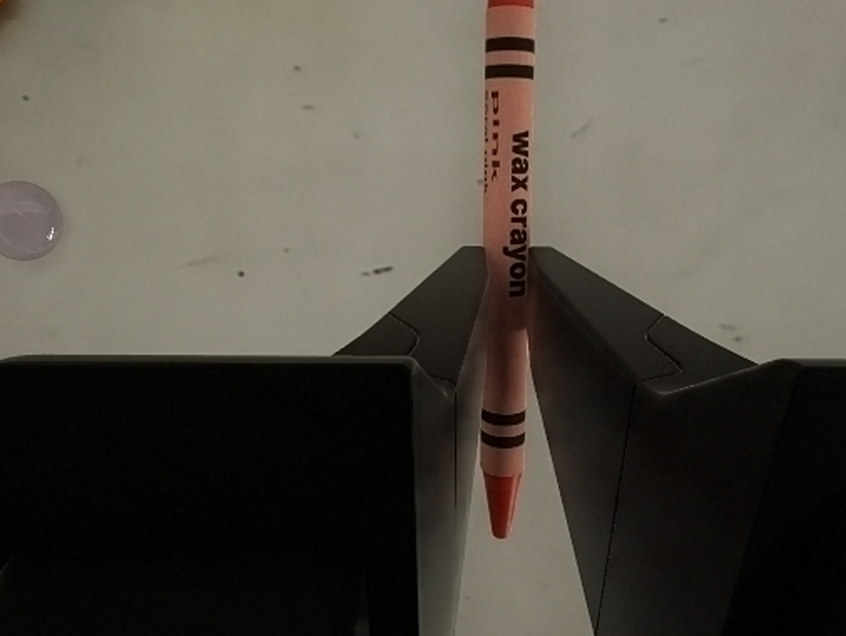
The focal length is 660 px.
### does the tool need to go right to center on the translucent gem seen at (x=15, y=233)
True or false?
False.

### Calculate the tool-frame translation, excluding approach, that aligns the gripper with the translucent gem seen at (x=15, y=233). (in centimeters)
Left: 11.1cm, down: 1.0cm.

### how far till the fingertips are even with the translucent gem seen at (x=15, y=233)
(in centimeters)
4.1cm.

